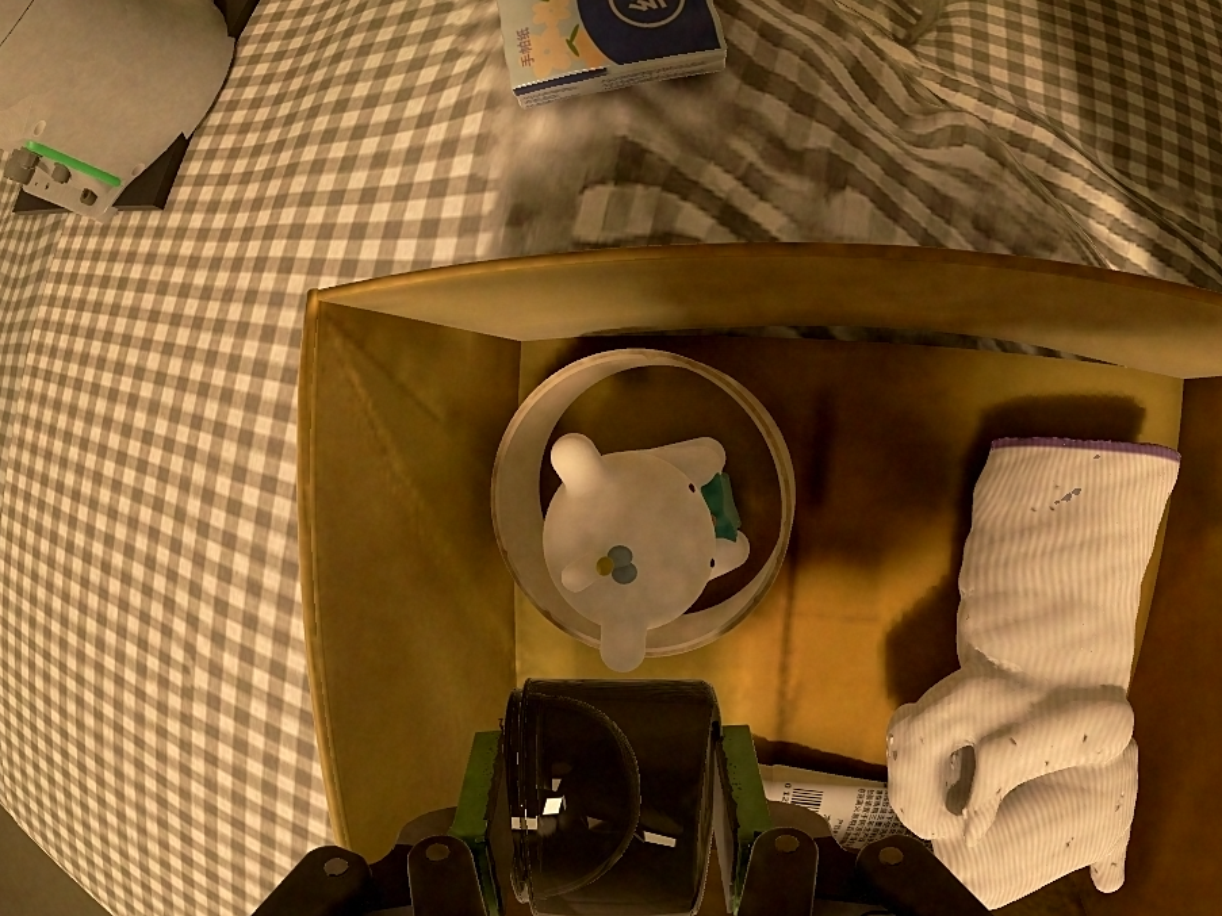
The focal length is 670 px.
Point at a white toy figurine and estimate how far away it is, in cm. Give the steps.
Pixel: (647, 505)
Edges: (642, 661), (649, 449)
Size in pixels = √((649 - 642)² + (661 - 449)²) = 212 px
Actual size ≈ 5.1 cm
Distance = focal length · actual size / size in pixels = 670 · 5.1 / 212 = 16.1 cm
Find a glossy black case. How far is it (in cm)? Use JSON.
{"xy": [589, 853], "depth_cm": 14.1}
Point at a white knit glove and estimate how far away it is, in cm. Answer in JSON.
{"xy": [984, 781], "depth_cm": 13.8}
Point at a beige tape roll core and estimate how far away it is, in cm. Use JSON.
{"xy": [543, 414], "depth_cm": 19.1}
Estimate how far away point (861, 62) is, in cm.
20.3
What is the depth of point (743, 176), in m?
0.198
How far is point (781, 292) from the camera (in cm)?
12.7
